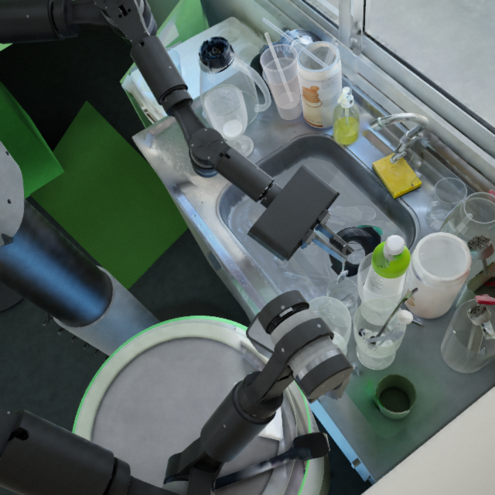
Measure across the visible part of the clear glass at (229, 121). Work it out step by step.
Real size ≈ 8.6 cm
Edge pixels: (212, 126), (247, 117)
Size in pixels = √((247 − 212)² + (126 − 117)²) = 36 px
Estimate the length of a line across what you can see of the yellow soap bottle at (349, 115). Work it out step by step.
Real size ≈ 6.3 cm
Edge pixels: (332, 115), (359, 115)
Size in pixels = 359 − 332 = 27 px
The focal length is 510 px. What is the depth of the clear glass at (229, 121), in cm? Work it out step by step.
Distance from the camera = focal length × real size / size in pixels = 510 × 8.6 / 36 = 121.8 cm
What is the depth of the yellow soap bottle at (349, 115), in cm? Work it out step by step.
Distance from the camera = focal length × real size / size in pixels = 510 × 6.3 / 27 = 119.0 cm
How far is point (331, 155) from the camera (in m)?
1.338
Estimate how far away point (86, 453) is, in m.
0.607
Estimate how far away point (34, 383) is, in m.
2.111
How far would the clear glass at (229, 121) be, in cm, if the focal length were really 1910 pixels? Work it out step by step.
Distance from the camera = focal length × real size / size in pixels = 1910 × 8.6 / 36 = 456.3 cm
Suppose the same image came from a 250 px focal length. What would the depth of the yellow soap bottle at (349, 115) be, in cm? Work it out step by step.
Distance from the camera = focal length × real size / size in pixels = 250 × 6.3 / 27 = 58.3 cm
